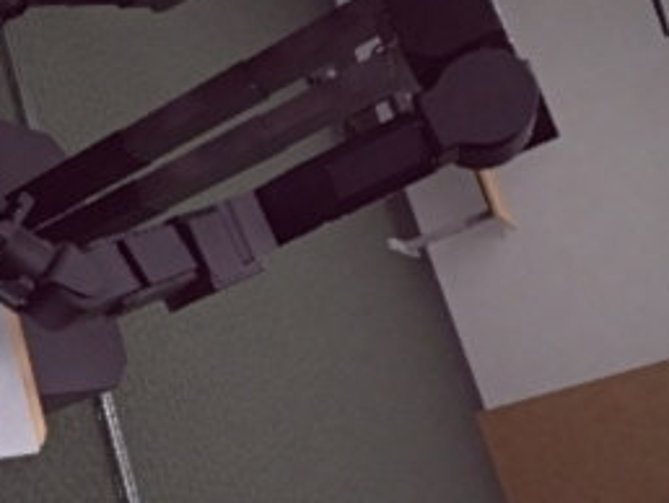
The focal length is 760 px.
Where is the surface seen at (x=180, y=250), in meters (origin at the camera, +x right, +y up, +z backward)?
(-0.180, 0.002, -0.865)

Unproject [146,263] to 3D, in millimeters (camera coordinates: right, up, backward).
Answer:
(-203, -12, -799)

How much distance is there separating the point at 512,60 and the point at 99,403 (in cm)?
133.0

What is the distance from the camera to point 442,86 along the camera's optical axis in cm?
93.8

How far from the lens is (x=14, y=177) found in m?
1.503

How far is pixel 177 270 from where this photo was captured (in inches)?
33.01

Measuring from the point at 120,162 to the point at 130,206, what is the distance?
8.7 cm

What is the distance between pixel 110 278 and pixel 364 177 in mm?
354

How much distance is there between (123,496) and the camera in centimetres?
178.5

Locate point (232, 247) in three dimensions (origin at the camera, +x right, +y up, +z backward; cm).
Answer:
(-12.9, 0.5, -94.2)

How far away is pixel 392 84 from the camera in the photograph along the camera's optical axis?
1.148 meters

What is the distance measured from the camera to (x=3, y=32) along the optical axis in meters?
2.033

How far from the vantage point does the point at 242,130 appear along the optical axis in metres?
1.187

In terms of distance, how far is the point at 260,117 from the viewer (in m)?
1.179

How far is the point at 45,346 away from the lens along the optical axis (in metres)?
1.394
